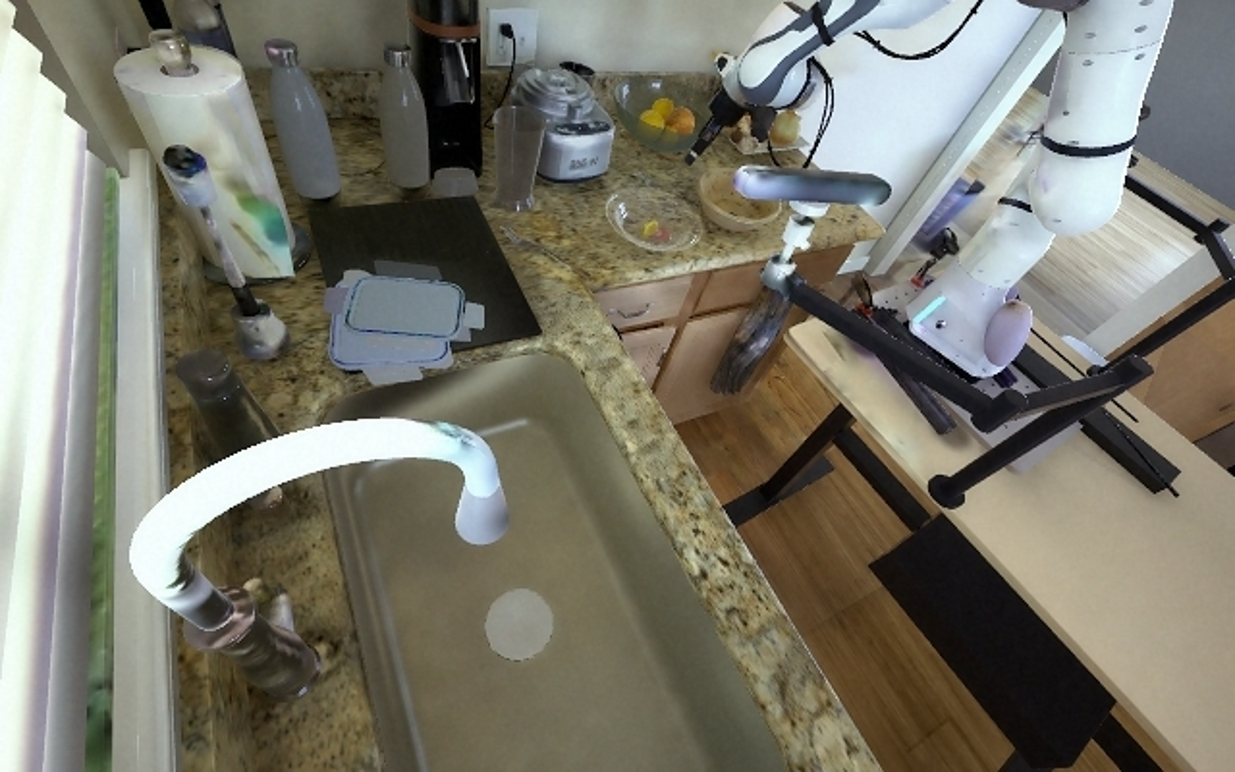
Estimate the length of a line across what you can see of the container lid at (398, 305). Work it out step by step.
True size ≈ 18.0 cm
Endpoints: (347, 301), (462, 310)
Size in the image = √((462 − 347)² + (310 − 301)²) = 115 px
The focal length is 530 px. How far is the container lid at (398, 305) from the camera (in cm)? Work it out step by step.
Depth = focal length × true size ÷ size in the image = 530 × 18.0 ÷ 115 = 83.0 cm
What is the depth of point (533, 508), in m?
1.002
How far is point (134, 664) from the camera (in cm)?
39.5
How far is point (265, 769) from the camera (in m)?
0.527
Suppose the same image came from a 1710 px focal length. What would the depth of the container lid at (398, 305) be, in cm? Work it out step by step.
Depth = focal length × true size ÷ size in the image = 1710 × 18.0 ÷ 115 = 267.7 cm
